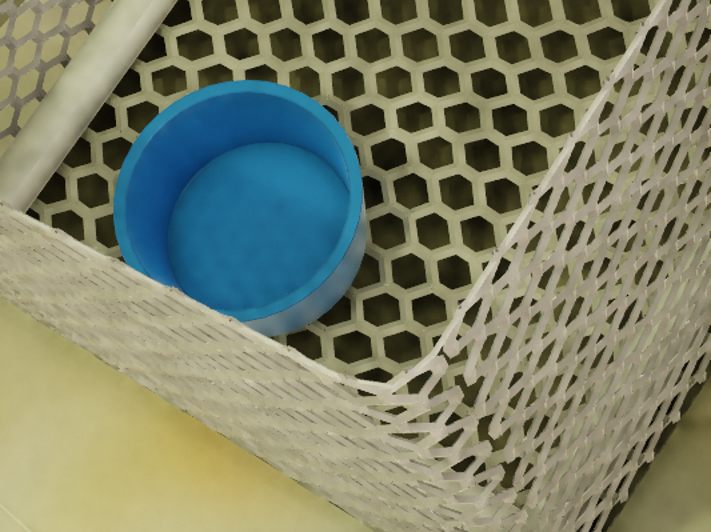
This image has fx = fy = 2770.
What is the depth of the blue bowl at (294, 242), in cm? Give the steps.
Physical size ≈ 11.7 cm
Edge pixels: (136, 139), (364, 255)
Size in the image = √((364 - 136)² + (255 - 139)²) = 256 px
Distance = focal length × physical size / size in the image = 2770 × 11.7 / 256 = 126.6 cm
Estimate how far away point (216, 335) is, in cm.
93.7
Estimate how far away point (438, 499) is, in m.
1.037
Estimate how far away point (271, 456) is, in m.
1.229
